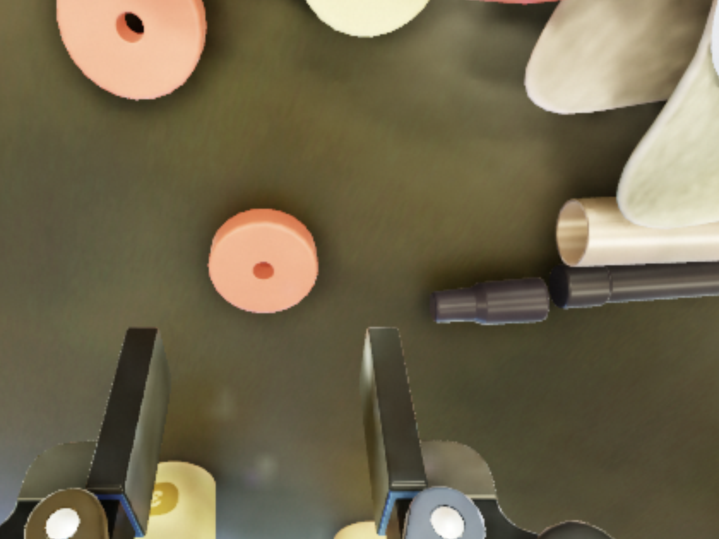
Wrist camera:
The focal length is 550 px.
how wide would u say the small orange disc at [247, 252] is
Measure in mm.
36 mm, roughly.

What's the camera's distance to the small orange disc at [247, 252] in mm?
Approximately 183 mm.

